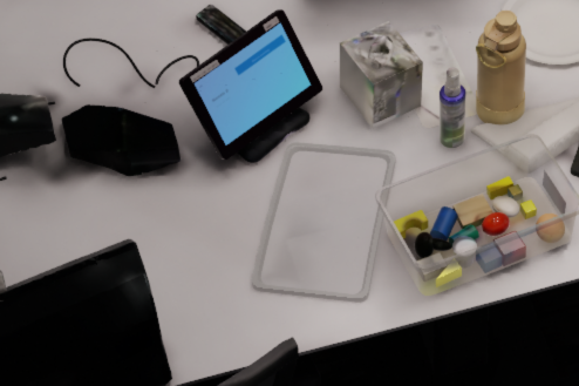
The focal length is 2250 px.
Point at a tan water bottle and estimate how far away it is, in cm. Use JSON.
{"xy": [504, 81], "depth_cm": 421.7}
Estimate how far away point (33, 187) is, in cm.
423.5
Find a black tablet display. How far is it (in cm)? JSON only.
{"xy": [234, 129], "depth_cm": 422.1}
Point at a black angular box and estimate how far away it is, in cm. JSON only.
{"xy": [136, 136], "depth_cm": 421.7}
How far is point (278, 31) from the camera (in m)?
4.264
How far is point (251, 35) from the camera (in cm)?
423.1
